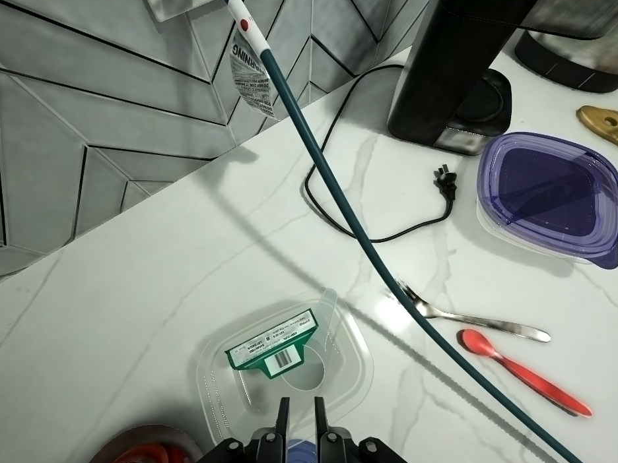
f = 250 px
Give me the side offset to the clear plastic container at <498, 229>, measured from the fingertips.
24.2 cm right.
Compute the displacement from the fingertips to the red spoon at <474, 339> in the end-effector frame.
20.4 cm right, 0.8 cm up, 12.5 cm forward.
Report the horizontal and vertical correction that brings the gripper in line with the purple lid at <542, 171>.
31.7 cm right, 22.2 cm up.
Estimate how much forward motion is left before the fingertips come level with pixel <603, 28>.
2.7 cm.
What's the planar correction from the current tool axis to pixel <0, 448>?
31.8 cm left, 9.3 cm down.
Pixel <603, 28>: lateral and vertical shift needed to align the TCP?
27.1 cm right, 31.2 cm up.
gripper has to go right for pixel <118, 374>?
No.
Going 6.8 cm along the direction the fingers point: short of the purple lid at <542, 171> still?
Yes.
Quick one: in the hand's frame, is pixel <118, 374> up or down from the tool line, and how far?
2.8 cm down.
